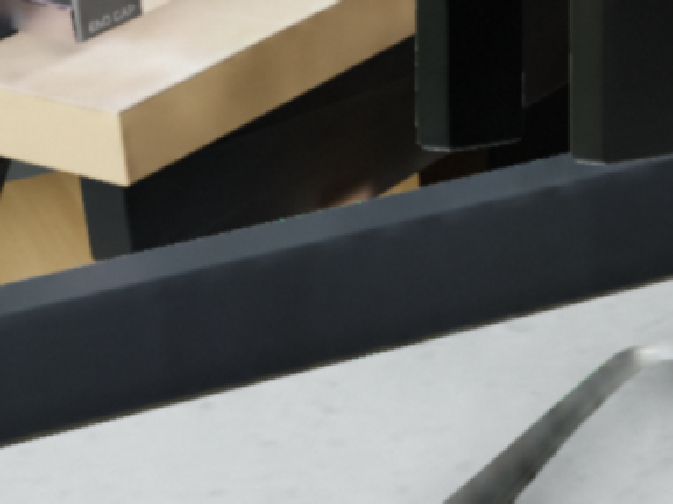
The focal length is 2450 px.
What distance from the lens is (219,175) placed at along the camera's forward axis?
1019mm

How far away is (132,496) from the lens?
429mm

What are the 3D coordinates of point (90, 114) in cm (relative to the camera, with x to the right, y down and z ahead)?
(-9.5, -5.3, 94.9)

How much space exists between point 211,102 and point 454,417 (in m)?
0.55

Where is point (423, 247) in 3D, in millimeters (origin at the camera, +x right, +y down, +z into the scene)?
(22, -1, 632)

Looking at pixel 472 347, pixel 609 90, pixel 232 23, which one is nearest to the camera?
pixel 609 90

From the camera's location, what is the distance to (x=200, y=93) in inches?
38.36

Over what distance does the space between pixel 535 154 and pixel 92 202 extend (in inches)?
11.86

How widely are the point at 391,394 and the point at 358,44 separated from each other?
606mm

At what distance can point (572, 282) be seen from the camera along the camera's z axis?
2.134 ft

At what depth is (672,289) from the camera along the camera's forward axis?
48.0cm

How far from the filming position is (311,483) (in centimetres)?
42.6

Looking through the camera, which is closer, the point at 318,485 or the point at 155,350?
the point at 318,485

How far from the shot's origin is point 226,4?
1.04 metres

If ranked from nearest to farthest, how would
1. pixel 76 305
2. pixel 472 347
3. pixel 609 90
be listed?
pixel 609 90, pixel 472 347, pixel 76 305

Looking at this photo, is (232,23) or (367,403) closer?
(367,403)

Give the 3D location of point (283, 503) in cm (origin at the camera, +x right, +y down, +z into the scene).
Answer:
(-0.9, 4.3, 42.1)

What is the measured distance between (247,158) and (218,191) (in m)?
0.02

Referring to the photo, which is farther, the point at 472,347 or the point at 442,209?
the point at 442,209

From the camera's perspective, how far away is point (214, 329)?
621 mm

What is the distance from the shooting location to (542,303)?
65.0 centimetres

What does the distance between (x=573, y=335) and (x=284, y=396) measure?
0.187ft

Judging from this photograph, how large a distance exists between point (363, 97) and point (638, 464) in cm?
67.5
